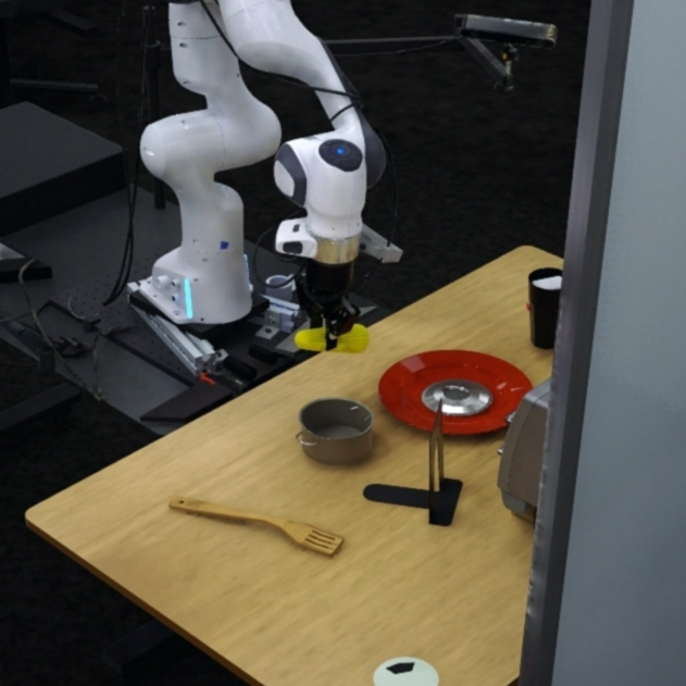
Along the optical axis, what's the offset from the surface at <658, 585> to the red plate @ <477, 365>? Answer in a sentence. That's about 0.56 m.
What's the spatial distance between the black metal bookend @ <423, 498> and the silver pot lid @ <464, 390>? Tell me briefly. Straight line: 0.30 m.
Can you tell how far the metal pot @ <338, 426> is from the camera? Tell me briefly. Maybe 2.83 m.
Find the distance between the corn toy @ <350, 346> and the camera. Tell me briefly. Looks like 2.85 m.
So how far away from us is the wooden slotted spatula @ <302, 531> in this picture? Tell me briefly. Estimated at 2.58 m.
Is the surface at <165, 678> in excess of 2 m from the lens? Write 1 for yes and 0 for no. 1
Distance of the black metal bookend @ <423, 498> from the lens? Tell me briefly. Somewhere near 2.66 m.
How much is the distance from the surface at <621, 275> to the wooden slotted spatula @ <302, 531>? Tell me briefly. approx 0.78 m
